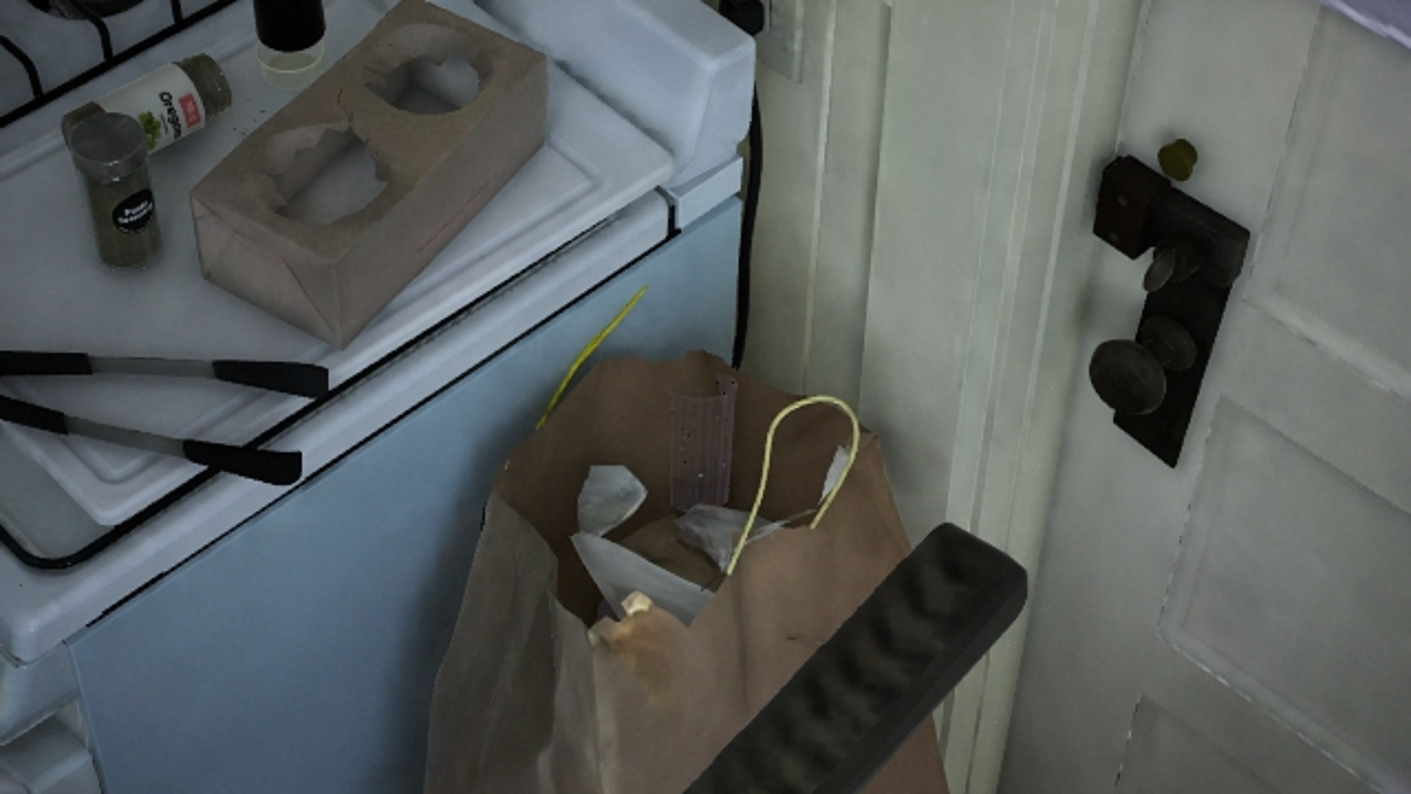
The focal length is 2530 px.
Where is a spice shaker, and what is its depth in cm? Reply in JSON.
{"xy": [135, 243], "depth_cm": 152.1}
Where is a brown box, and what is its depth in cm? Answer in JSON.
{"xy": [300, 232], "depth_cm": 146.0}
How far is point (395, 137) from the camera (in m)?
1.51
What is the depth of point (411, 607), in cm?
169.7
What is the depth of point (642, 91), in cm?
164.2
